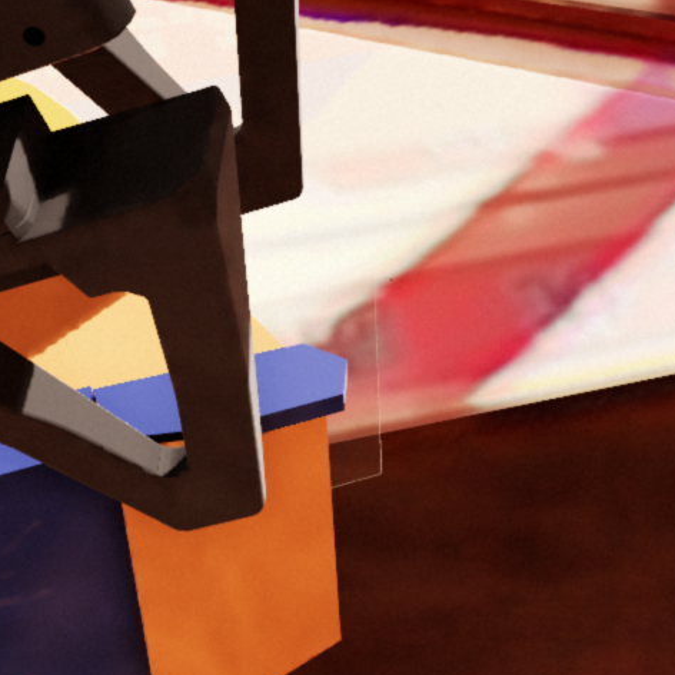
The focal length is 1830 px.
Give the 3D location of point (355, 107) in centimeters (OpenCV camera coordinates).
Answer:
(0.4, -5.6, 44.4)

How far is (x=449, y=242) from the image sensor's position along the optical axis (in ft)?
1.32

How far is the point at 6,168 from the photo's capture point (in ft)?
0.68

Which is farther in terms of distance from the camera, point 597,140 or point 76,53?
point 597,140

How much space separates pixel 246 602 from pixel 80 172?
102 mm

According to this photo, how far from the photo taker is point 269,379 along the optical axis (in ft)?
0.91

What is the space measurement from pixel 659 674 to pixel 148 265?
24.9 cm

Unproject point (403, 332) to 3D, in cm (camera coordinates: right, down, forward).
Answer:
(1.4, -0.1, 37.9)

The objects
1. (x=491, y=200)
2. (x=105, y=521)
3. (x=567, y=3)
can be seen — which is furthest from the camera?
(x=567, y=3)

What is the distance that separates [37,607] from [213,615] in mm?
28

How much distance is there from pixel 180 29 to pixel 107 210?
27.9 centimetres

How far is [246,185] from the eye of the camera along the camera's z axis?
0.32 meters

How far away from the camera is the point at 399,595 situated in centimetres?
38.7

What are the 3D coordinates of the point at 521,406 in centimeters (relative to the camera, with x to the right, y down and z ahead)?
(3.6, 1.4, 36.0)

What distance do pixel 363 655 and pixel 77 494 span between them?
0.453 ft

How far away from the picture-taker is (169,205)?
0.20 metres

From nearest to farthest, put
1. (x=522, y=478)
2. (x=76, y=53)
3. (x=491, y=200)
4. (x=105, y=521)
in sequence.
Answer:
1. (x=76, y=53)
2. (x=105, y=521)
3. (x=522, y=478)
4. (x=491, y=200)

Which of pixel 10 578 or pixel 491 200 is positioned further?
pixel 491 200

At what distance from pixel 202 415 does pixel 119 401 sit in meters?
0.03

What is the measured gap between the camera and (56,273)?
225 millimetres

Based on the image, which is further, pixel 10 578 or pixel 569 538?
pixel 569 538

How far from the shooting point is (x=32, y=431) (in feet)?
0.82

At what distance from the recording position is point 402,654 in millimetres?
399
